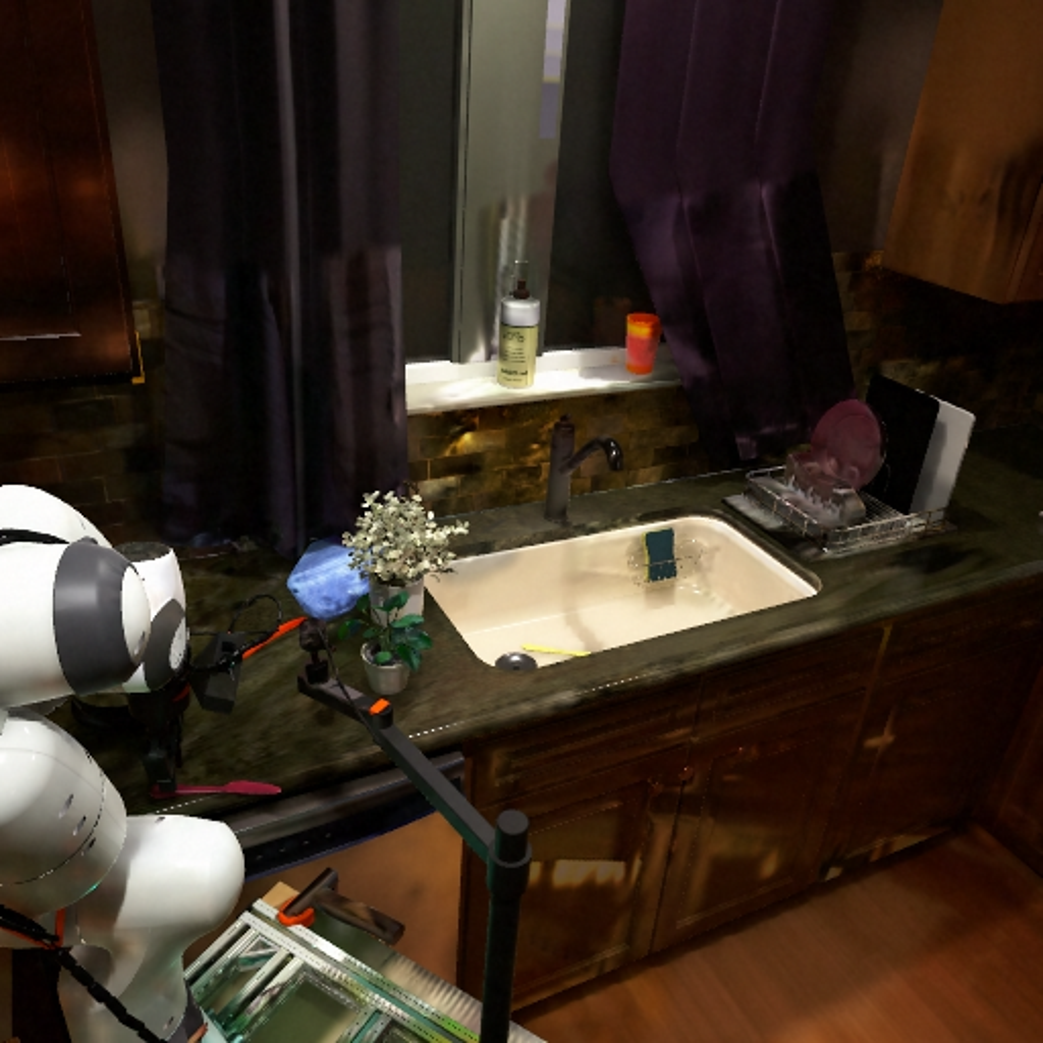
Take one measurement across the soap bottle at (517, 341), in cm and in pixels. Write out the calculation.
Physical size ≈ 22.5 cm
Endpoints: (515, 388), (521, 279)
Size in the image = sqrt((521 - 515)^2 + (388 - 279)^2) = 109 px
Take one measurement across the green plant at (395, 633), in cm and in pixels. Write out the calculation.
Physical size ≈ 11.4 cm
Endpoints: (360, 655), (422, 617)
Size in the image = sqrt((422 - 360)^2 + (655 - 617)^2) = 73 px
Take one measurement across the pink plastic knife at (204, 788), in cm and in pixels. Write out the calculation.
Physical size ≈ 16.5 cm
Endpoints: (151, 791), (278, 786)
Size in the image = sqrt((278 - 151)^2 + (791 - 786)^2) = 127 px
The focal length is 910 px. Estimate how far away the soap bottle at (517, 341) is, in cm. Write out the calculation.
Distance from the camera = focal length * physical size / size in the image = 910 * 22.5 / 109 = 187.8 cm
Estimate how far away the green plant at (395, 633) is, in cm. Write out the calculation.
Distance from the camera = focal length * physical size / size in the image = 910 * 11.4 / 73 = 142.1 cm
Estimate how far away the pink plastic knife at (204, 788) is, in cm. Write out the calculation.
Distance from the camera = focal length * physical size / size in the image = 910 * 16.5 / 127 = 118.2 cm
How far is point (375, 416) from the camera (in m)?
1.745
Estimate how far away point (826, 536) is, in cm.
193.3
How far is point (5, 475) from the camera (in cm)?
154.9
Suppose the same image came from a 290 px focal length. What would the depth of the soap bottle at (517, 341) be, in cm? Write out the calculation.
Distance from the camera = focal length * physical size / size in the image = 290 * 22.5 / 109 = 59.9 cm
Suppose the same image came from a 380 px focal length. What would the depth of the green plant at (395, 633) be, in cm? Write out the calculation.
Distance from the camera = focal length * physical size / size in the image = 380 * 11.4 / 73 = 59.3 cm
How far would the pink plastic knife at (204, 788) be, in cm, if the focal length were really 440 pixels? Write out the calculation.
Distance from the camera = focal length * physical size / size in the image = 440 * 16.5 / 127 = 57.2 cm
